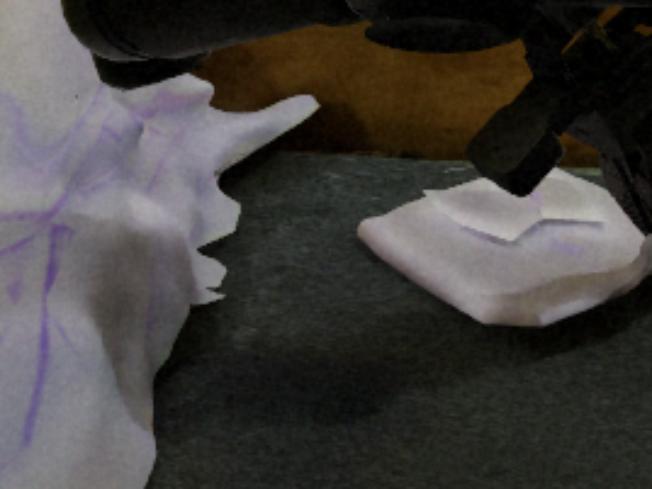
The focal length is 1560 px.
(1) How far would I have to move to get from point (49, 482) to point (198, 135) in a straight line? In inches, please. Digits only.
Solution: 17.7
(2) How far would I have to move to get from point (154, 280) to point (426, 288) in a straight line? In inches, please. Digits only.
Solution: 8.8
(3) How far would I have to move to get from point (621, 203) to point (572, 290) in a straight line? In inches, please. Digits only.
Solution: 3.0
